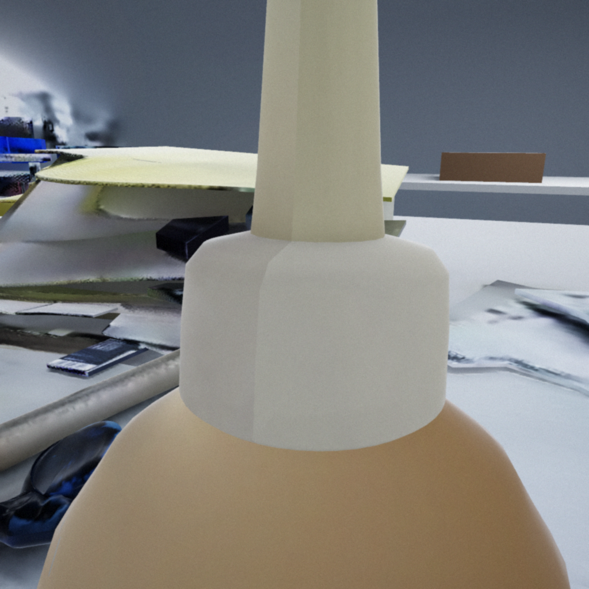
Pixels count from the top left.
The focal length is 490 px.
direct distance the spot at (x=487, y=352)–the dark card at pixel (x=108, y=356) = 309mm
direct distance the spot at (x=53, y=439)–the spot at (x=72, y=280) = 230mm
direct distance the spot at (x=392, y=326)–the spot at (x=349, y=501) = 15mm
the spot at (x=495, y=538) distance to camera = 44mm
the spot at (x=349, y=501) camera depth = 42mm
